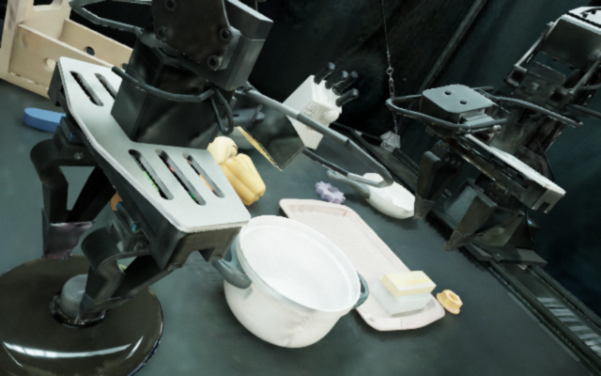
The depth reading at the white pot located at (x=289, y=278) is 39 cm.
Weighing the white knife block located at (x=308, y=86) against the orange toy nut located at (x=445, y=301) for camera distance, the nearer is the orange toy nut.
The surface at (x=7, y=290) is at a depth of 24 cm.
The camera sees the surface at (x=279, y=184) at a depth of 58 cm.
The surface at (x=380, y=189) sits 70 cm from the camera.
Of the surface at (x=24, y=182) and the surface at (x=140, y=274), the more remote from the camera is the surface at (x=24, y=182).
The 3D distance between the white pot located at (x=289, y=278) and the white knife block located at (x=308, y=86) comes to 44 cm.
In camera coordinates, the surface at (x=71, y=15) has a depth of 67 cm.
